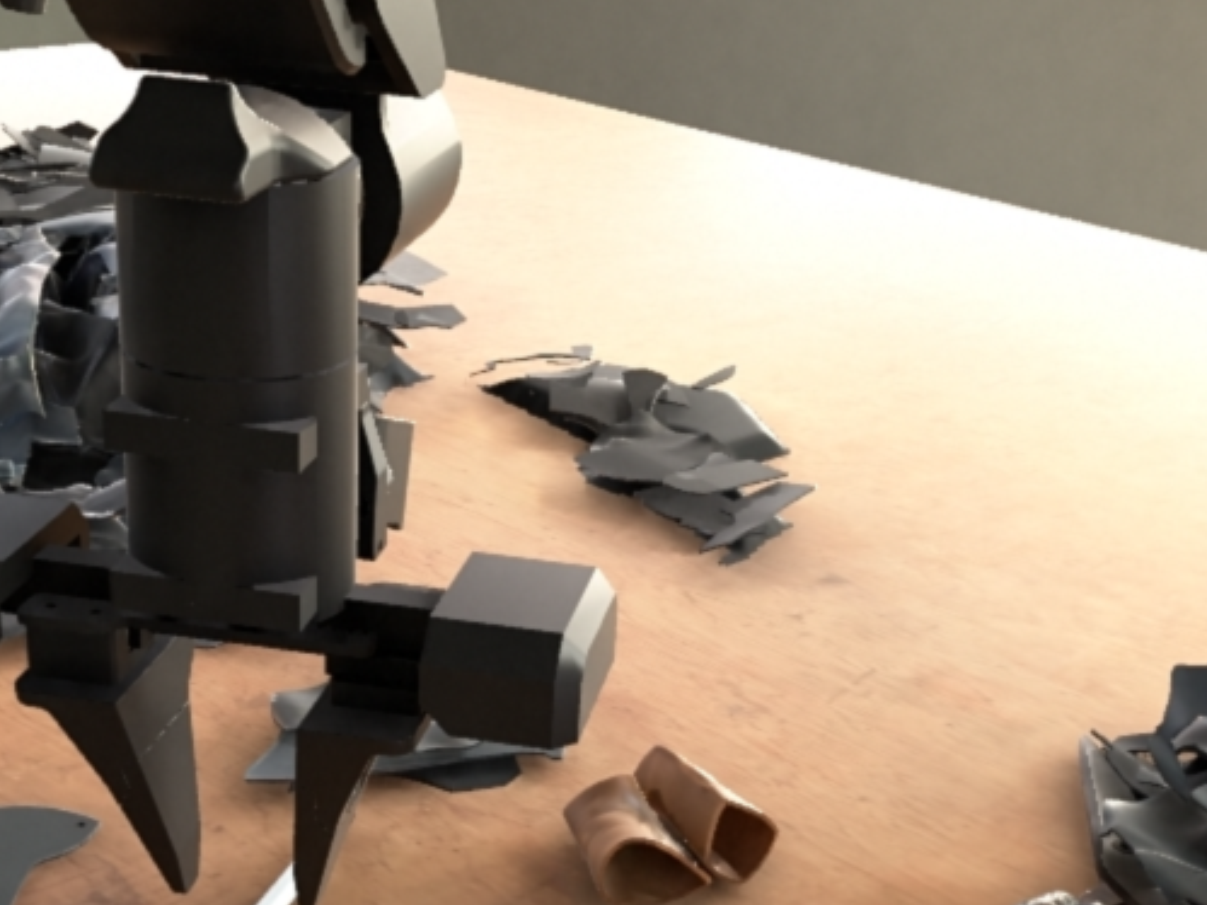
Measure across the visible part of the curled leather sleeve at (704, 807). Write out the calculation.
Physical size ≈ 2.2 cm
Edges: (683, 839), (720, 785)
Size in the image = √((720 − 683)² + (839 − 785)²) = 65 px
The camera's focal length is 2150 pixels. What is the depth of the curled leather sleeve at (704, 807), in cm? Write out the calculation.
Depth = focal length × physical size ÷ size in the image = 2150 × 2.2 ÷ 65 = 72.8 cm
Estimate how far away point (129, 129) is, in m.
0.47
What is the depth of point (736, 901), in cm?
69.1
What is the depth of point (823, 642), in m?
0.88
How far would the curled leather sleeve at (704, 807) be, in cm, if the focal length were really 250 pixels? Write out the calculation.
Depth = focal length × physical size ÷ size in the image = 250 × 2.2 ÷ 65 = 8.5 cm
